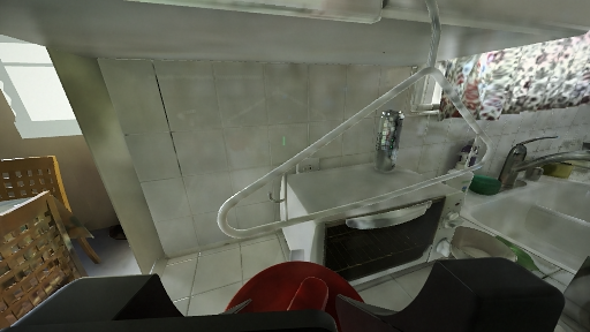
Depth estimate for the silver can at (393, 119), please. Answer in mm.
Looks like 462 millimetres.
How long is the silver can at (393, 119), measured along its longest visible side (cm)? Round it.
Approximately 16 centimetres.
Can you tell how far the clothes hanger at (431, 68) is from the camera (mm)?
It's roughly 180 millimetres from the lens.
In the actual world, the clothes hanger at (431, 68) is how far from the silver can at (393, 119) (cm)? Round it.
Just about 30 centimetres.
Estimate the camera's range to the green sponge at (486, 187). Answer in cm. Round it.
That's 75 centimetres.
